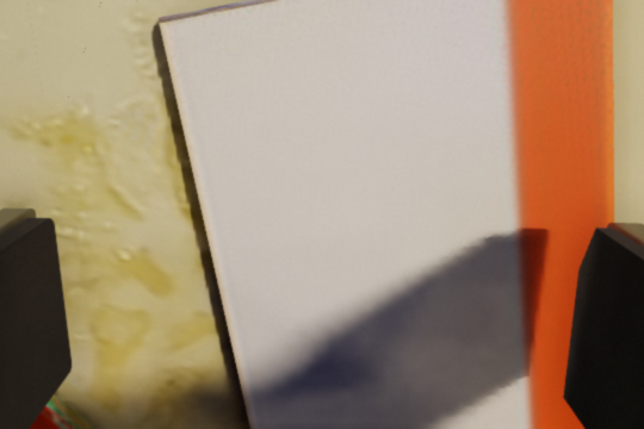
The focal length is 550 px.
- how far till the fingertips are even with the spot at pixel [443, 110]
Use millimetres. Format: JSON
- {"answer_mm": 11}
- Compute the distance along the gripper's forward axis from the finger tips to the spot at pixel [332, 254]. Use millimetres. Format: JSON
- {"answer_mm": 11}
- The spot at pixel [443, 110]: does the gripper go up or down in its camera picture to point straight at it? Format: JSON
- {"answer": "up"}
